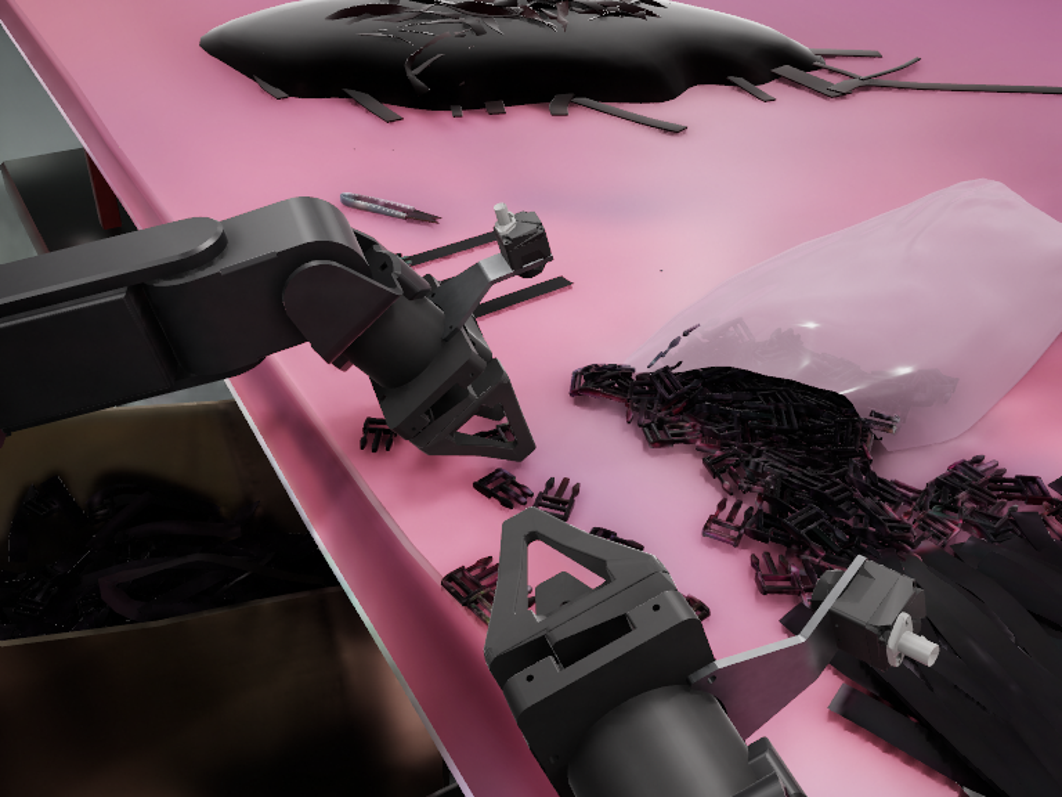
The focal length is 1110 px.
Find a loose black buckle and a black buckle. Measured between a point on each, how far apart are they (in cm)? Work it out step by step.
Loose black buckle: pixel (567, 502), depth ≈ 65.9 cm
Black buckle: pixel (820, 439), depth ≈ 68.2 cm
Difference in the image plane ≈ 16.1 cm
Depth difference = 68.2 − 65.9 = 2.3 cm
Straight-line distance = √(difference in the image plane² + depth difference²) = √(16.1² + 2.3²) = 16.3 cm
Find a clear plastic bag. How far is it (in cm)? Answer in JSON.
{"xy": [958, 281], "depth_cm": 81.5}
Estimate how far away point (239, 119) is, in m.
1.180
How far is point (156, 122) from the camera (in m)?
1.168
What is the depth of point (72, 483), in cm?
92.7
